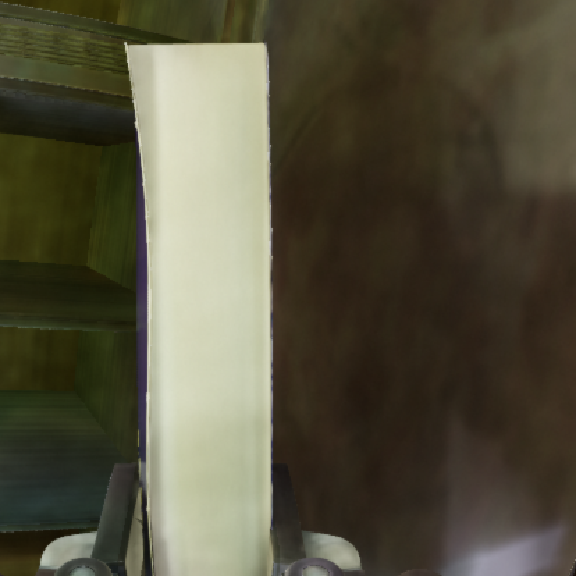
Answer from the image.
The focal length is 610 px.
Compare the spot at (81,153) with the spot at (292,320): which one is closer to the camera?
the spot at (292,320)
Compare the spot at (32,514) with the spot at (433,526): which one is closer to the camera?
the spot at (433,526)
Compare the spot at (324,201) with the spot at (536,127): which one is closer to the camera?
the spot at (536,127)
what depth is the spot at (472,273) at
188 mm
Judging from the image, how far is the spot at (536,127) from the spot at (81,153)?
439 mm
